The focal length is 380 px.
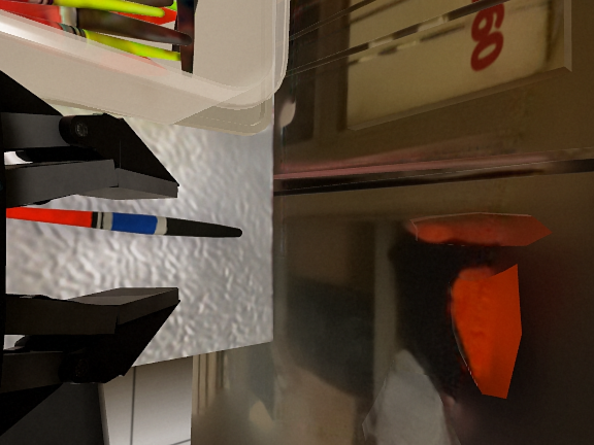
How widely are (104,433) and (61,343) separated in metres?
0.65

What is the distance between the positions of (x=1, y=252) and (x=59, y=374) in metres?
0.05

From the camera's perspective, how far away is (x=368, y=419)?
429 mm

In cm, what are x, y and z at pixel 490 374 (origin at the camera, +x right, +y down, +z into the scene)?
(16.2, 12.6, 30.2)

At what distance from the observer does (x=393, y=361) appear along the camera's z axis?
0.41 metres

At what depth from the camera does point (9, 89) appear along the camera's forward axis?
0.10 meters

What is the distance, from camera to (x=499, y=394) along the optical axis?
0.29 metres

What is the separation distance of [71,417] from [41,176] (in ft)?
2.14

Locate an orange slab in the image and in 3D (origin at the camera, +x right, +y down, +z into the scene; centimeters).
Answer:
[481,309], at (16.5, 7.8, 32.5)

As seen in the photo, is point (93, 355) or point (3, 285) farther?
point (93, 355)

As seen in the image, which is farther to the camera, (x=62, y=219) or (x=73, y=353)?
(x=62, y=219)

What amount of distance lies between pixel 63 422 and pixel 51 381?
62.6cm

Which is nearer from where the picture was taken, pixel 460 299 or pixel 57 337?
pixel 57 337

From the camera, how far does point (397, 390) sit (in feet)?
1.31

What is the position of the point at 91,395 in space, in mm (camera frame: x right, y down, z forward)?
(-313, 268, 630)

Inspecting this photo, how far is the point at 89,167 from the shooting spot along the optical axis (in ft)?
0.37

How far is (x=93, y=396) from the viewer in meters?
0.63

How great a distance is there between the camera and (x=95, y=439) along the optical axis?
63.0cm
